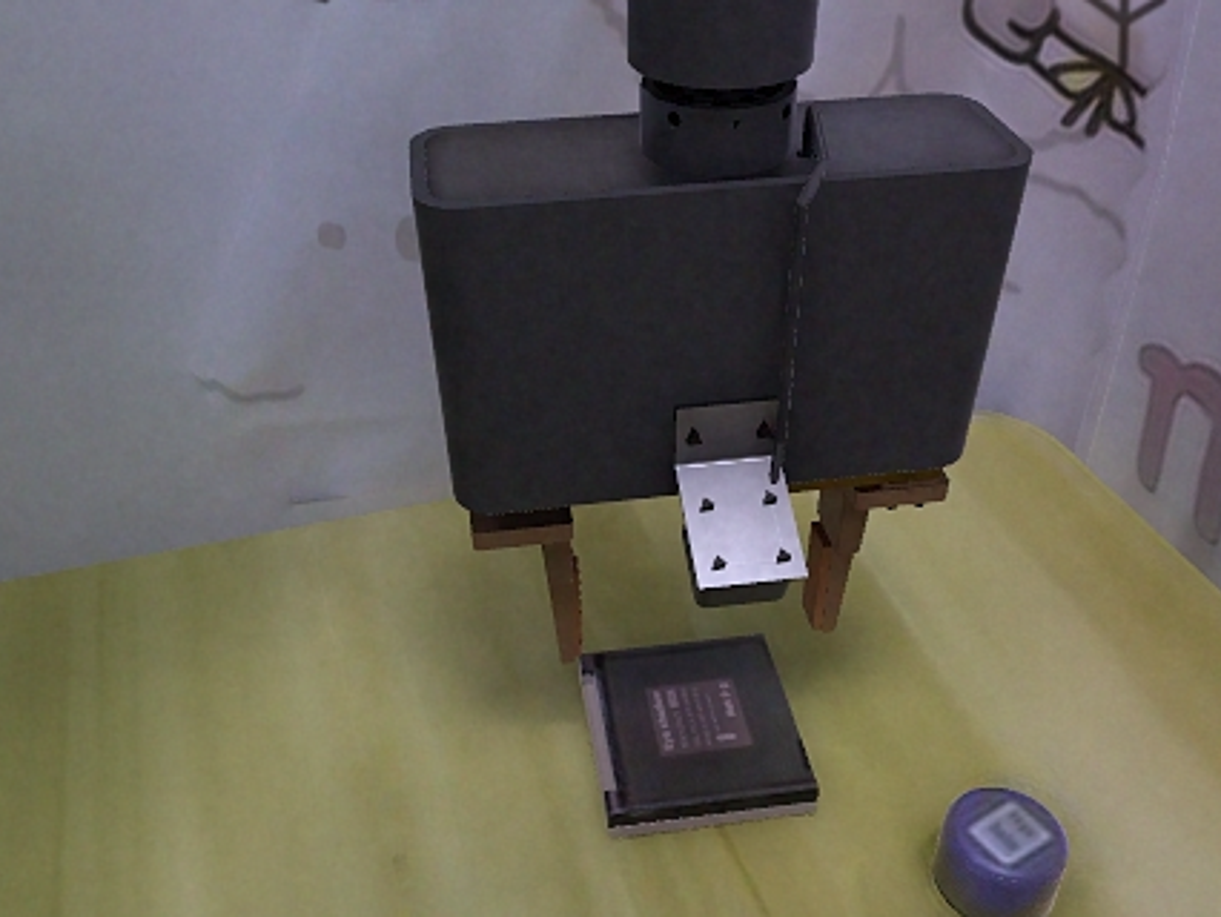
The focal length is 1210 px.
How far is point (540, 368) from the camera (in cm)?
28.8
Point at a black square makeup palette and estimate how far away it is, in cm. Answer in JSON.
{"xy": [692, 757], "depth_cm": 37.6}
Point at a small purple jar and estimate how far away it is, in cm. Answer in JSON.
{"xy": [993, 866], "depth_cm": 33.2}
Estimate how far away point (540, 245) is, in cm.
26.9
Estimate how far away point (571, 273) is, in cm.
27.4
